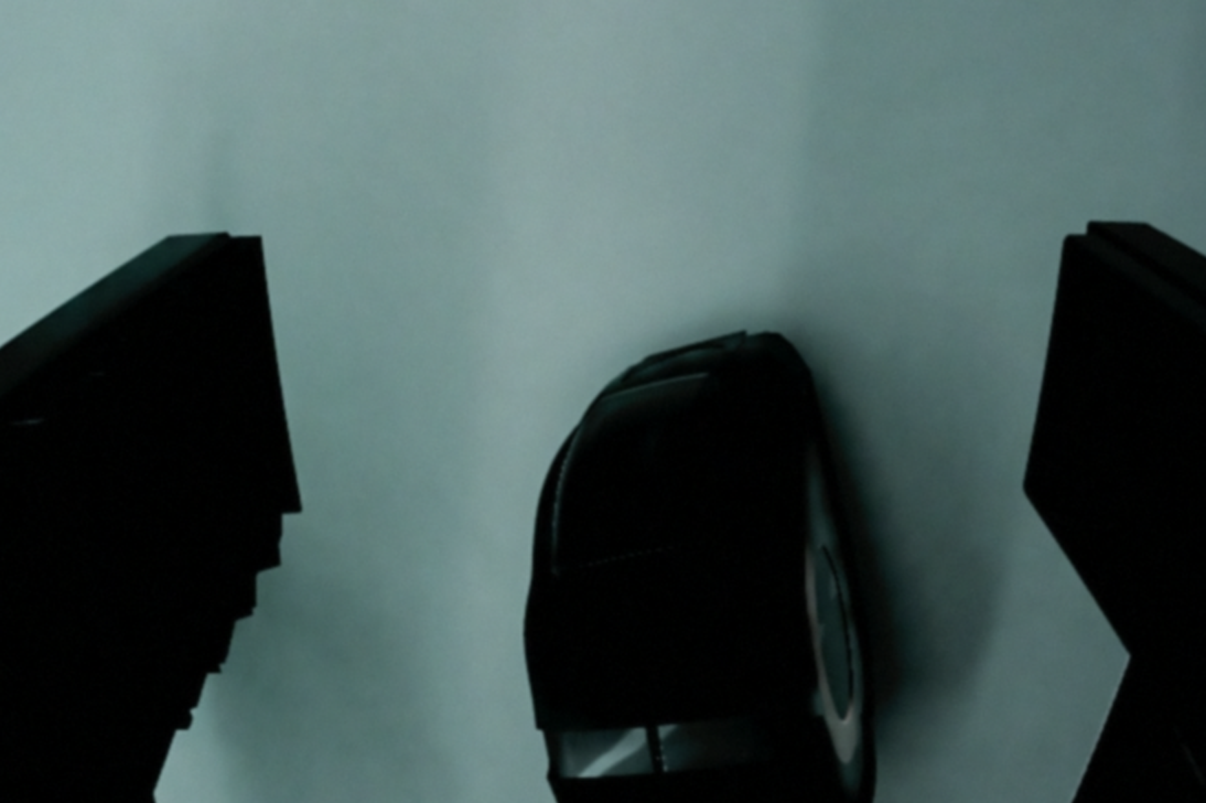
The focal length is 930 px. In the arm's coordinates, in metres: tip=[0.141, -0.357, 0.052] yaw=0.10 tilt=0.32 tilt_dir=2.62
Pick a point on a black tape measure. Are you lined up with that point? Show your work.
Black tape measure: at (656, 518)
Going straight down, the gripper lands at: (788, 246)
Error right in the image ≈ -0.010 m
Error up in the image ≈ -0.031 m
Image right, in the arm's axes = (cos(yaw), sin(yaw)) = (cos(0.10), sin(0.10)) = (0.995, 0.100)
Image up, in the arm's axes = (-sin(yaw), cos(yaw)) = (-0.100, 0.995)
Move = error right · image right + error up · image up = -0.010 · (0.995, 0.100) + (-0.031) · (-0.100, 0.995) = (-0.007, -0.032) m
Target = tip + move = (0.141, -0.357) + (-0.007, -0.032) = (0.134, -0.389) m
Length of the move = √((-0.007)² + (-0.032)²) = 0.033 m
Lined up (within 0.02 m)? 0.033 ≥ 0.02, so no
